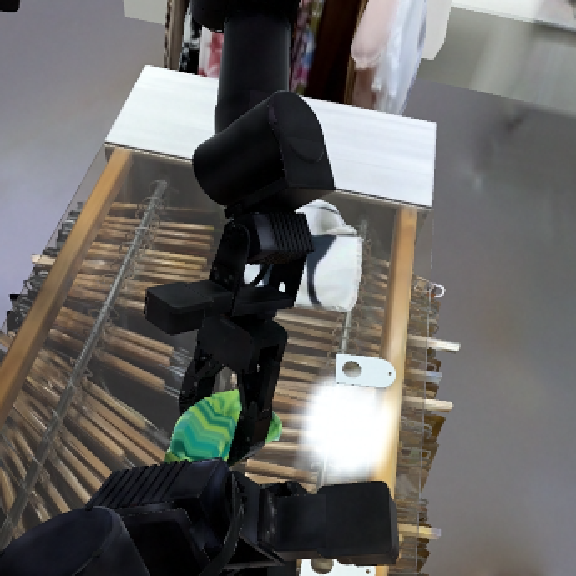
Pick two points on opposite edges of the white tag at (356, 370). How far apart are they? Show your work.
Real size ≈ 8.8 cm
Endpoints: (335, 368), (395, 374)
Apparent size = sqrt((395 - 335)^2 + (374 - 368)^2) = 60 px
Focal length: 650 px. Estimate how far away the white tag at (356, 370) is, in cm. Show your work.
Depth = focal length * real size / apparent size = 650 * 8.8 / 60 = 95.3 cm
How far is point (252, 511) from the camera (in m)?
0.404
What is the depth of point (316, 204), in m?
1.089
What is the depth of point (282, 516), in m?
0.423
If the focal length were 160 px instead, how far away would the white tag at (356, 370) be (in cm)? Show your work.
Depth = focal length * real size / apparent size = 160 * 8.8 / 60 = 23.5 cm
